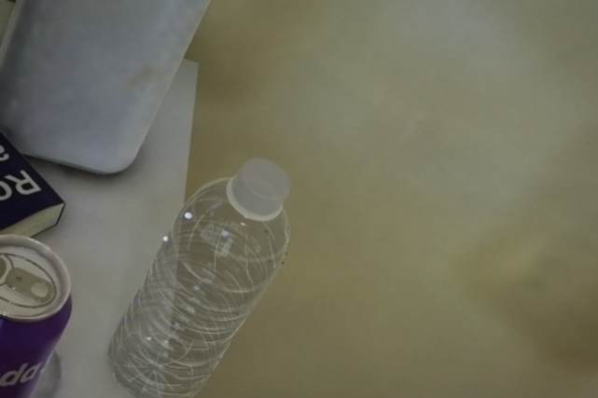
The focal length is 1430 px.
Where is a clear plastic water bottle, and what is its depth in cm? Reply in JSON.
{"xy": [215, 246], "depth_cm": 75.7}
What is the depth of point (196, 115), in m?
1.18
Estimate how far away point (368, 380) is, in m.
1.45
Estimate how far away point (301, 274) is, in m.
1.33
